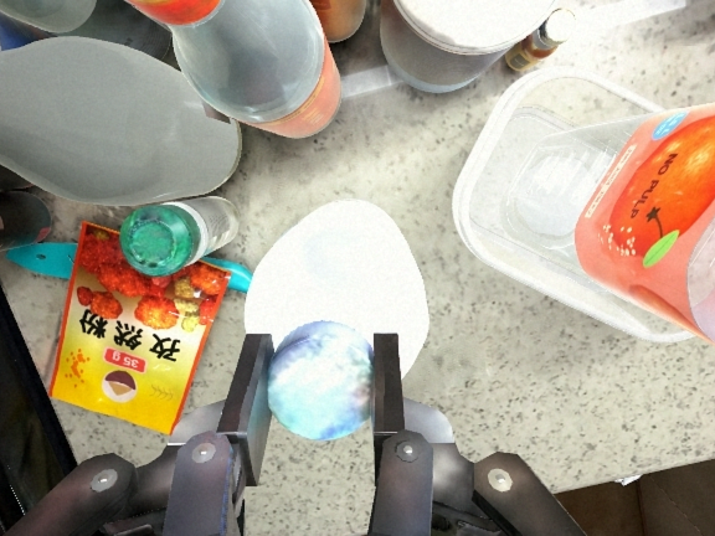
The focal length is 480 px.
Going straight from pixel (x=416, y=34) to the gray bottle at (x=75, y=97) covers 151 millimeters.
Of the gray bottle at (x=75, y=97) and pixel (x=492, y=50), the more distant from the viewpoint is pixel (x=492, y=50).
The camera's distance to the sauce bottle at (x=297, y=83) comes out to 212 millimeters.
